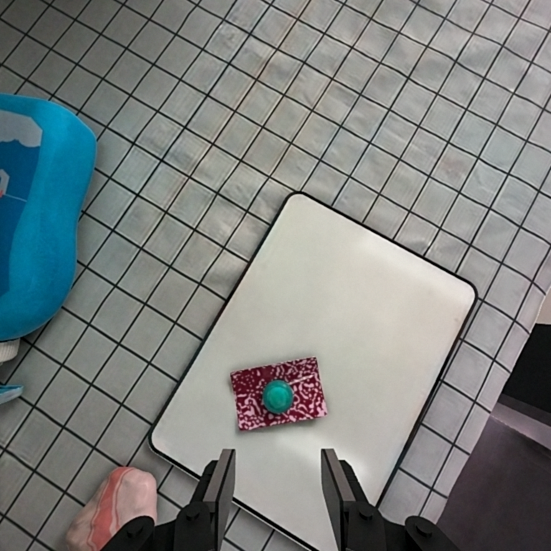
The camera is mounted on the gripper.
**Let me know whether the small teal disc exceeds 0.7 inches in width.
A: No
B: Yes**
B: Yes

**What's the distance from my viewpoint to the small teal disc?
A: 17.1 inches
B: 12.1 inches
C: 8.6 inches**
C: 8.6 inches

